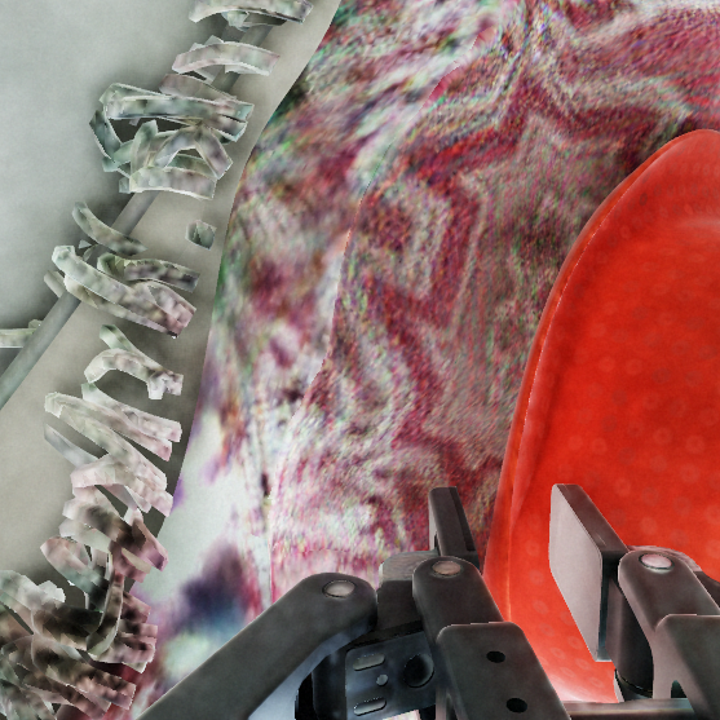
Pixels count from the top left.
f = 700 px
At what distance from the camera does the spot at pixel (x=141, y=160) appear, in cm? around 18.9 centimeters
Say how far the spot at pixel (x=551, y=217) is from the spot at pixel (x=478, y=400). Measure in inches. around 2.3 inches
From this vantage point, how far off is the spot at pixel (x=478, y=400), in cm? around 19.9 centimeters
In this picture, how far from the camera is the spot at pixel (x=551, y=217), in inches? around 8.0 inches
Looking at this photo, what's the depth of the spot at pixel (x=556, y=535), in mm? around 160 millimeters
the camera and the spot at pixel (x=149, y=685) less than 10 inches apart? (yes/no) yes
